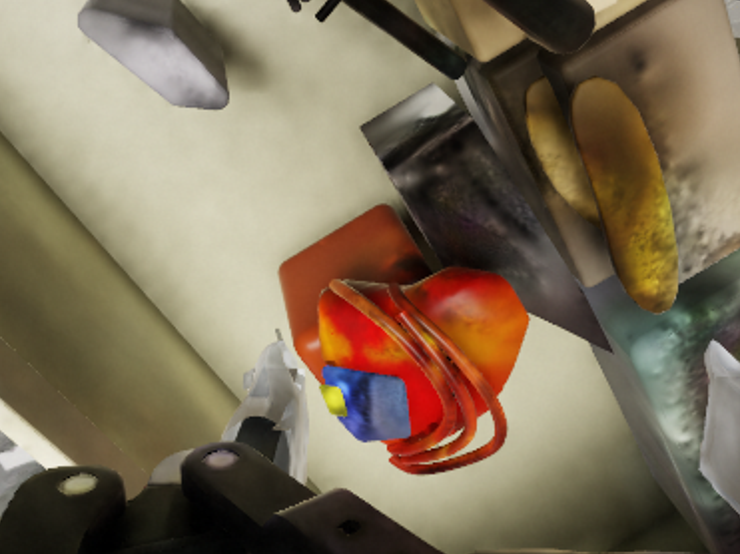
### Tell me the distance from the viewpoint to the dark angular block at (415, 146).
34.3 centimeters

### Is pixel (655, 138) more remote from the camera than pixel (44, 425)?
yes

### Length of the straight line joining the dark angular block at (415, 146) and pixel (238, 206)?
10.8 centimeters

### Give me the depth of the small faceted block at (172, 50).
27.9 centimeters

### I need to know which of pixel (555, 60) and pixel (84, 238) is farther from the camera.
pixel (84, 238)

### What depth does the camera see pixel (100, 264) at?
38.2 centimeters

### What is the direct line distance between the small faceted block at (172, 50) and pixel (100, 264)?
14.1 centimeters

